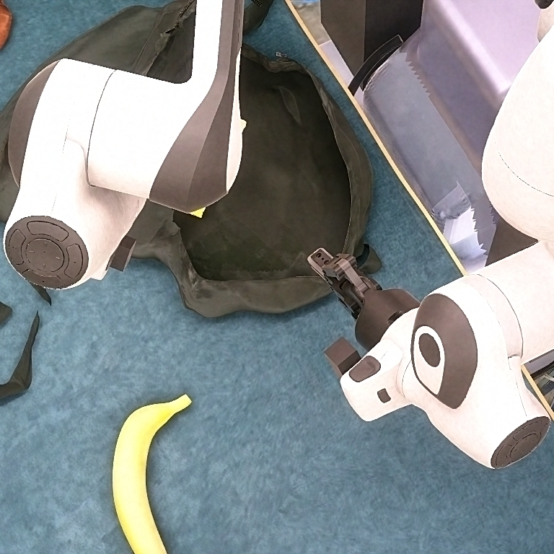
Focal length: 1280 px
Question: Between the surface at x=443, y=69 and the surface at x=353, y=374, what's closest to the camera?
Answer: surface at x=353, y=374

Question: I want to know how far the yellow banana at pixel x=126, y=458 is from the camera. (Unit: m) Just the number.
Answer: 1.44

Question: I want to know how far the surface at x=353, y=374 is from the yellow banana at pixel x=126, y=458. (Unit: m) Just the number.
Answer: 0.32

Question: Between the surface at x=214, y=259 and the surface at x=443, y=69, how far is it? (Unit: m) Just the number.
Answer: 0.42

